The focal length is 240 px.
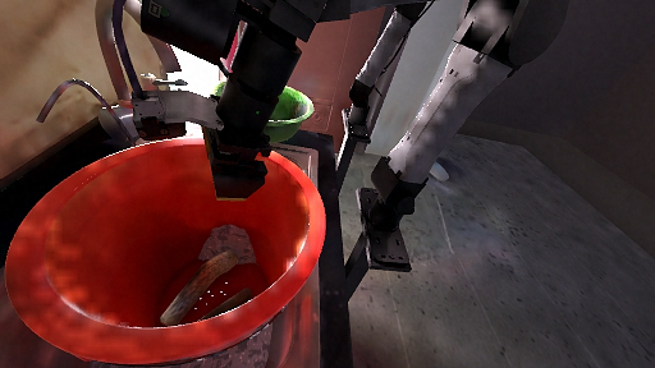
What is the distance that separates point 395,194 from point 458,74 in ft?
0.642

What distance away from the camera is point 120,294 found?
37.1 centimetres

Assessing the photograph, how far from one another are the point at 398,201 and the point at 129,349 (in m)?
0.369

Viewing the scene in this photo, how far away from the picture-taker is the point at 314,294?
15.18 inches

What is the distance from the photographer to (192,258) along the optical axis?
1.824 feet

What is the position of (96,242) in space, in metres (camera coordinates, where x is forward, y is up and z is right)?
(0.340, -0.082, -0.324)

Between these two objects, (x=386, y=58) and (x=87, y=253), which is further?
(x=386, y=58)

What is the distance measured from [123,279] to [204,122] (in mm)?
328

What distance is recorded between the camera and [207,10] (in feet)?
0.631

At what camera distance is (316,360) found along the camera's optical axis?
32.1 centimetres

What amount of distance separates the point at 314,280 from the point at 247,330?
0.573 ft

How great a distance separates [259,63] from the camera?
0.737ft

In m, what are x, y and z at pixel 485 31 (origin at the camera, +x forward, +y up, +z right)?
(0.286, 0.180, 0.186)

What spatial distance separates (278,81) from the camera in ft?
0.794

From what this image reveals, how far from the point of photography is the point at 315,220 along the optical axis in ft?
1.167

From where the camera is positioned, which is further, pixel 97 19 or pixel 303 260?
pixel 97 19

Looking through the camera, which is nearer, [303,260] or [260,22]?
[260,22]
